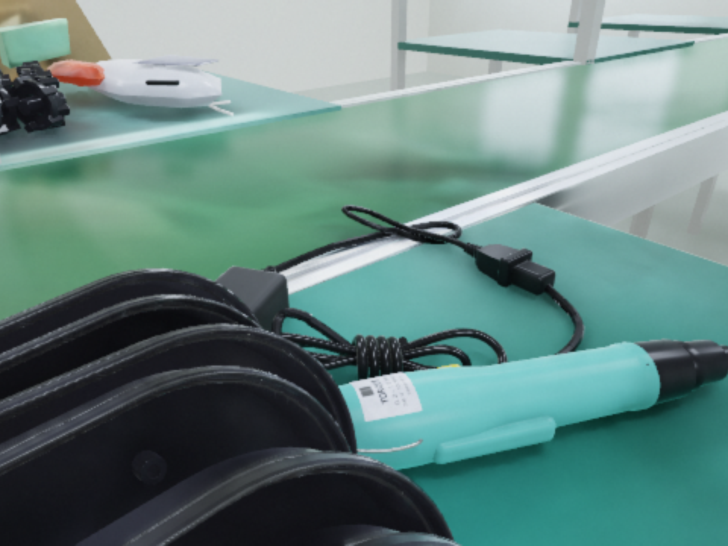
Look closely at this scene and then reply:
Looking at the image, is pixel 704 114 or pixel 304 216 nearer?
pixel 304 216

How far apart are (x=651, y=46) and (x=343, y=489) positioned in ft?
6.285

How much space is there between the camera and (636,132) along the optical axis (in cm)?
83.3

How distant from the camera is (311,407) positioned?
7.12 inches

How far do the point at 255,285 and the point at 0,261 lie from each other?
282 millimetres

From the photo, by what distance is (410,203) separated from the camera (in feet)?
1.912

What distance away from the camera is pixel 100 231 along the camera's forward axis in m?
0.526

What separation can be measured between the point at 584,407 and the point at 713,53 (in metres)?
1.763

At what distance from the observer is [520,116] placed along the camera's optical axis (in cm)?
94.4

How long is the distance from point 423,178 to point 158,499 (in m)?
0.574

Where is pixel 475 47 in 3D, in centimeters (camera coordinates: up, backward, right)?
(72.6, -176.0, 35.8)

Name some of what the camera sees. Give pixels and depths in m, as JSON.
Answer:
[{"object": "black cord connector", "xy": [489, 260], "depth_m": 0.414}, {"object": "teal electric screwdriver", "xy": [402, 420], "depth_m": 0.236}]

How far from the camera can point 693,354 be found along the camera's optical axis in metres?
0.289

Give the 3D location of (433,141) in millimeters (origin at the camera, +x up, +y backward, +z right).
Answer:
(194, -804, 101)

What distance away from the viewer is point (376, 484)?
15.3 cm

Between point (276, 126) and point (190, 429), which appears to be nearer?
point (190, 429)

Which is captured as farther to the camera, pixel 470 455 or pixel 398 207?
pixel 398 207

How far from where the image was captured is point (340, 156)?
2.432 feet
